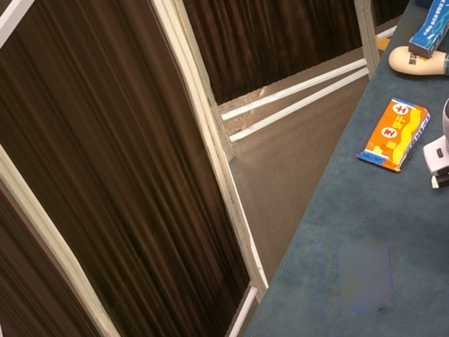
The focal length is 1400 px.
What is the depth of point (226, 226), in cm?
328.7
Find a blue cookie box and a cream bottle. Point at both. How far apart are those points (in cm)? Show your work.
Blue cookie box: at (431, 42), depth ~ 312.6 cm
Cream bottle: at (410, 61), depth ~ 316.6 cm
Difference across the image ~ 5.6 cm
Depth difference = 316.6 - 312.6 = 4.0 cm
Total distance = sqrt(difference across the image**2 + depth difference**2) = sqrt(5.6**2 + 4.0**2) = 6.9 cm
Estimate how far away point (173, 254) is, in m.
3.05
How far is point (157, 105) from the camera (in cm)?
272.6
